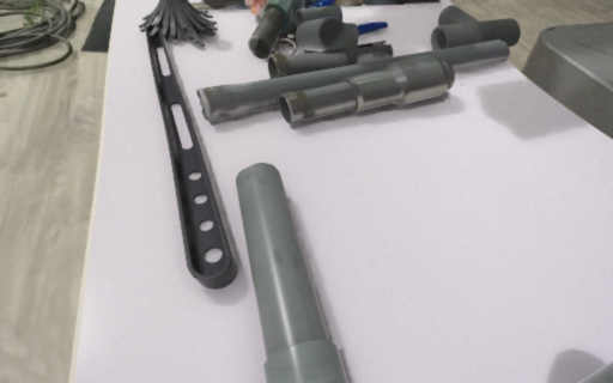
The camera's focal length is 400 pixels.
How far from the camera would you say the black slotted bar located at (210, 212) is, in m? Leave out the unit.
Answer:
0.234
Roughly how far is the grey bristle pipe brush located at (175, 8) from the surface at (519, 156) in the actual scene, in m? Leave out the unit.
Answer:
0.322
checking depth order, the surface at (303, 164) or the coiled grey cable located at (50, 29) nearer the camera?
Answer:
surface at (303, 164)
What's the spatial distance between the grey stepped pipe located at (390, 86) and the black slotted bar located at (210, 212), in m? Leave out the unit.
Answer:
0.169
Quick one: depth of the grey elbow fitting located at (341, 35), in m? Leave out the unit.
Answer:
0.338
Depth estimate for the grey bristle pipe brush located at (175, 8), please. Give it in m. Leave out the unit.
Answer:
0.369
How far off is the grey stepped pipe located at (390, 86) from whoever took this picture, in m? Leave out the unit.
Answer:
0.306
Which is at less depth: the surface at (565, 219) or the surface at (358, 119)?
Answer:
surface at (565, 219)
